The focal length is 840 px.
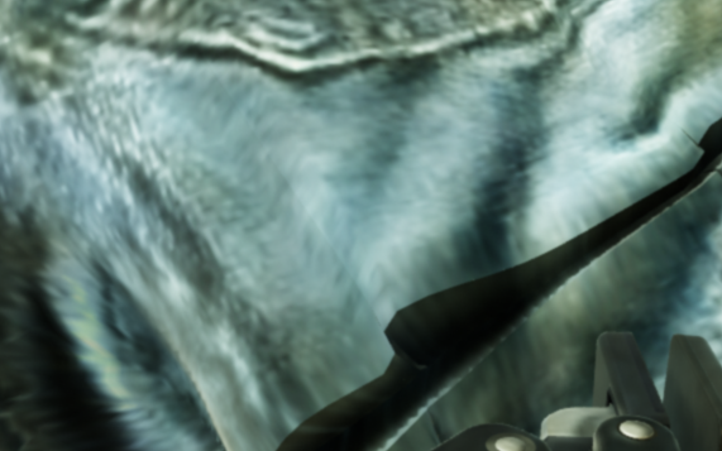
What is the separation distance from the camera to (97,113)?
7.20 inches

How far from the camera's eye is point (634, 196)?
184 millimetres

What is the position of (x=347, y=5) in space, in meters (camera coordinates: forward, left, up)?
(0.201, 0.003, 0.052)

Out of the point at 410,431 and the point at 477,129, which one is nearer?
the point at 410,431

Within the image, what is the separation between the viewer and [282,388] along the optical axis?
0.525 ft

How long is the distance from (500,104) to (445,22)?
26 mm

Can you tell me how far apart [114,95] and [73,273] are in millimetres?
44

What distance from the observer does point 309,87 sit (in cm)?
18.4

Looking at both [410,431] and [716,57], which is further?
[716,57]

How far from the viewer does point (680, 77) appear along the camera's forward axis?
199 mm

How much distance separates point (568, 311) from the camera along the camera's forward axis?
179mm

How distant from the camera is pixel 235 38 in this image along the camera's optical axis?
0.615 feet

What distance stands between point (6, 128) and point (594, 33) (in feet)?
0.47

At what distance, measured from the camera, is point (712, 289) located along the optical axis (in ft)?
0.55

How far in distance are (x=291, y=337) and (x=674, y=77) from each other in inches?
4.44

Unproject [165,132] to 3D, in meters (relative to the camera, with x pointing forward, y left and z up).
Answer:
(0.174, 0.039, 0.019)

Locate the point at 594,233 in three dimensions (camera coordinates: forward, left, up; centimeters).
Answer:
(18.5, -5.3, -0.2)

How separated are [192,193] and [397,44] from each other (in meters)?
0.07

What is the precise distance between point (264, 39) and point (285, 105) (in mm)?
19

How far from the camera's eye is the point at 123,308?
20.8 cm
